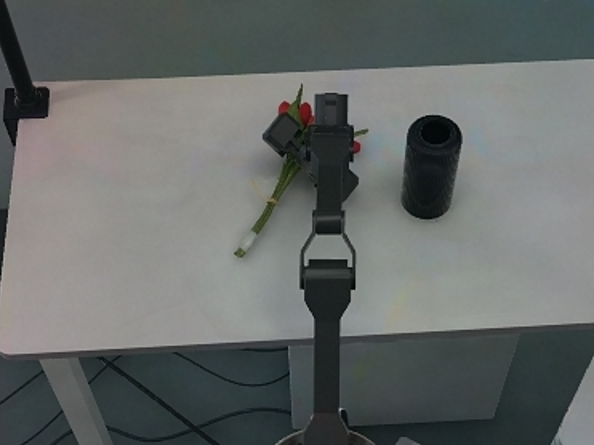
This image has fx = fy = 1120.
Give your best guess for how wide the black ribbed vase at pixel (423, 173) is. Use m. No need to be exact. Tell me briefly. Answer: Around 0.1 metres, I'd say.
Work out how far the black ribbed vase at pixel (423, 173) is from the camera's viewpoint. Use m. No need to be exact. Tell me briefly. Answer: It's roughly 1.9 metres from the lens.
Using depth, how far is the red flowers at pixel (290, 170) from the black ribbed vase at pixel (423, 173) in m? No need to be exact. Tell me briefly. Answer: Just about 0.3 metres.
